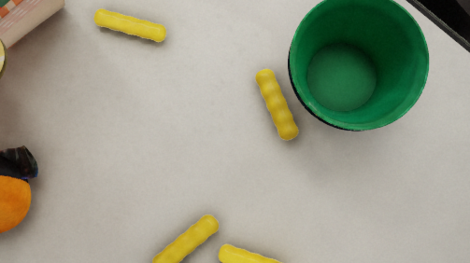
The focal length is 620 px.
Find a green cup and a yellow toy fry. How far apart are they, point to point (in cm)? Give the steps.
Green cup: pixel (358, 43), depth ~ 42.8 cm
Yellow toy fry: pixel (146, 29), depth ~ 44.6 cm
Difference across the image ~ 14.8 cm
Depth difference = 44.6 - 42.8 = 1.8 cm
Total distance = sqrt(difference across the image**2 + depth difference**2) = sqrt(14.8**2 + 1.8**2) = 14.9 cm
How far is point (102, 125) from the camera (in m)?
0.45
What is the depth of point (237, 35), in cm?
45.4
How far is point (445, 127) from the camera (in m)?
0.44
